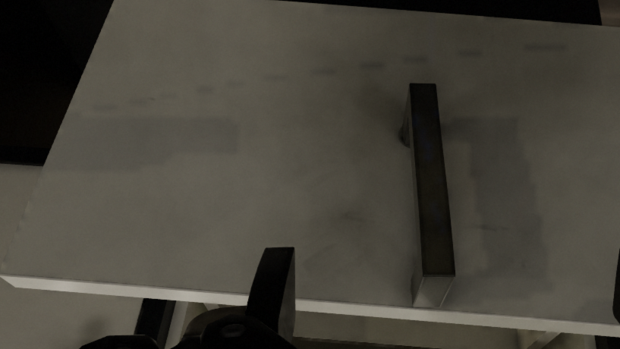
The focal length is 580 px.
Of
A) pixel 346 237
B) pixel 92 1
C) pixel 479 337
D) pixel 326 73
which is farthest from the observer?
pixel 92 1

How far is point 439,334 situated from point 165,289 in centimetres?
37.6

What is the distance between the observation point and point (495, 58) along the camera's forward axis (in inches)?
11.42

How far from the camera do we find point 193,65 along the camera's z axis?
11.64 inches

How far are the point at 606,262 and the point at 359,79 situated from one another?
5.51 inches

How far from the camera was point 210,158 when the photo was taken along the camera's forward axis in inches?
10.58

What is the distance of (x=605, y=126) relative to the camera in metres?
0.267

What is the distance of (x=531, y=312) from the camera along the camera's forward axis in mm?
227

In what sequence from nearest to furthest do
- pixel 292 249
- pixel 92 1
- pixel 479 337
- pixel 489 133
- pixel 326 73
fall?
pixel 292 249, pixel 489 133, pixel 326 73, pixel 479 337, pixel 92 1

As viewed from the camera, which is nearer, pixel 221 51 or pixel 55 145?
pixel 55 145

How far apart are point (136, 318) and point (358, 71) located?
280 millimetres

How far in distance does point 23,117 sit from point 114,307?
50.8cm

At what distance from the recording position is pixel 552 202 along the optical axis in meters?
0.250

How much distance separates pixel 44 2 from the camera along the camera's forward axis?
87.0 centimetres

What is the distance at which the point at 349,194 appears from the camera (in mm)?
256

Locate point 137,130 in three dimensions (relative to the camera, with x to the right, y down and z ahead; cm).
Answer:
(-7.9, -2.1, 27.8)

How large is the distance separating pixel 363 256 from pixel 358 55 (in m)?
0.109

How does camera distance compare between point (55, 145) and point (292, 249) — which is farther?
point (55, 145)

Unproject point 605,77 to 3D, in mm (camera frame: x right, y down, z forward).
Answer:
(150, -49, 281)

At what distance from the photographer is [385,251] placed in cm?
24.3

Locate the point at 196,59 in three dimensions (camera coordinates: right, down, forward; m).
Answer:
(-0.056, -0.058, 0.297)

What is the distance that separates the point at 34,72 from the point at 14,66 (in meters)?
0.048

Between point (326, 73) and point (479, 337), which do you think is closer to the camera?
point (326, 73)
